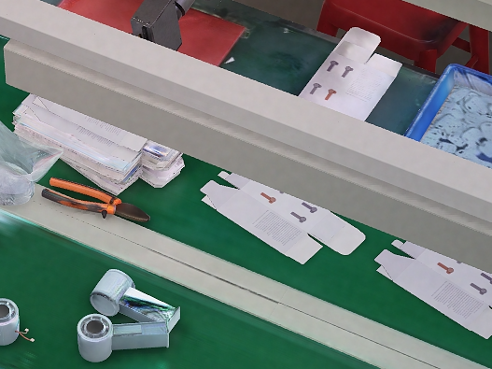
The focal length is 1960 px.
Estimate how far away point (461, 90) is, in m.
3.702
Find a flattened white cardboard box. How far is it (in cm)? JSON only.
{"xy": [253, 199], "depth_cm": 353.9}
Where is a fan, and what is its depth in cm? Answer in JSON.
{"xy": [112, 299], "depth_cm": 332.1}
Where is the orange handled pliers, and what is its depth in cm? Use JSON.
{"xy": [119, 208], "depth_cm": 350.3}
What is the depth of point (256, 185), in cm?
356.2
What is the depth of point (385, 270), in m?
3.426
